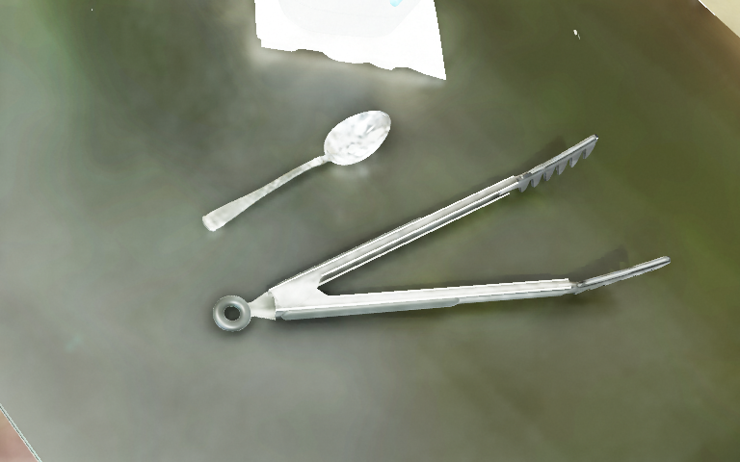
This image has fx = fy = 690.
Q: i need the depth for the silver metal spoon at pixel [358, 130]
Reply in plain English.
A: Close to 527 mm.
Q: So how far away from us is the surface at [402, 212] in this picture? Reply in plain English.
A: Estimated at 512 mm.
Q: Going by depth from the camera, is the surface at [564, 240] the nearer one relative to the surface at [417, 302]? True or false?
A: False.
